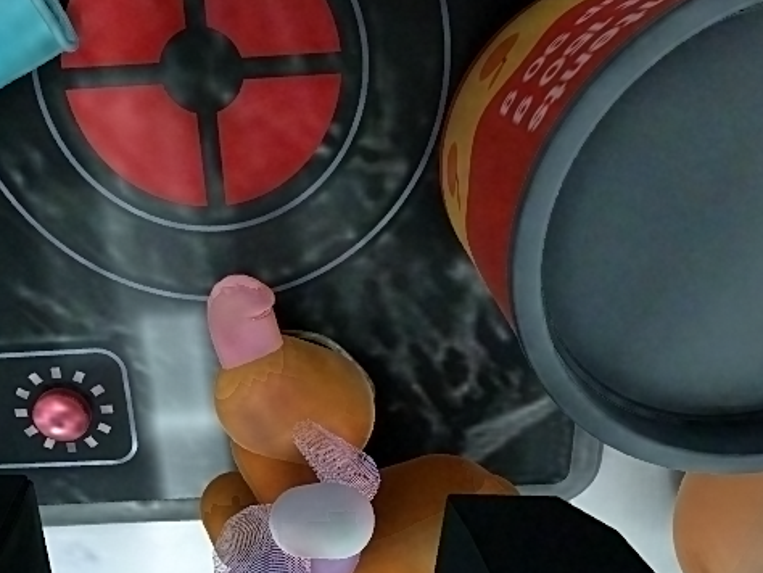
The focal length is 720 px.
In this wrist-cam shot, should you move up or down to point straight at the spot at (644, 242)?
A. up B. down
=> A. up
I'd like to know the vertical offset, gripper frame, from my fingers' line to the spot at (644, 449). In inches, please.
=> up 0.3 in
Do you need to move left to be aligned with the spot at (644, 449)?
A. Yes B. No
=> B. No
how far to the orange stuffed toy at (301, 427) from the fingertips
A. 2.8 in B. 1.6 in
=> B. 1.6 in
